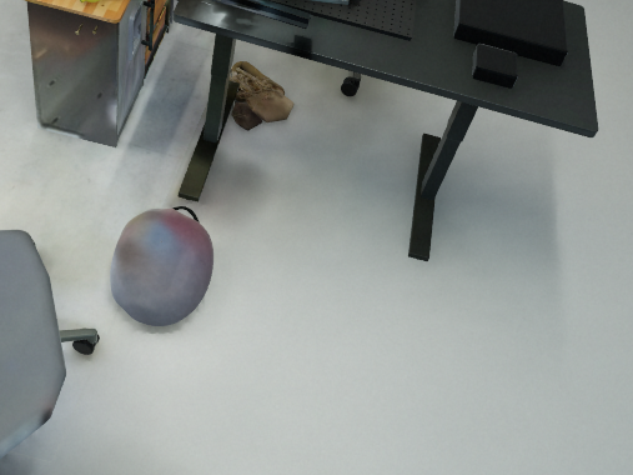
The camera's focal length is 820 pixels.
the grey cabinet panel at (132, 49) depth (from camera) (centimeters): 267
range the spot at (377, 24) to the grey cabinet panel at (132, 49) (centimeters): 84
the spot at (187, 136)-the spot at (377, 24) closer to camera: spot at (377, 24)
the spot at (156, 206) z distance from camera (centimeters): 272
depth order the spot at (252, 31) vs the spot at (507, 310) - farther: spot at (507, 310)
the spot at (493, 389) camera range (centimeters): 253
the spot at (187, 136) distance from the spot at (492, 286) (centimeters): 119
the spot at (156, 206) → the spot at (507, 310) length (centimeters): 122
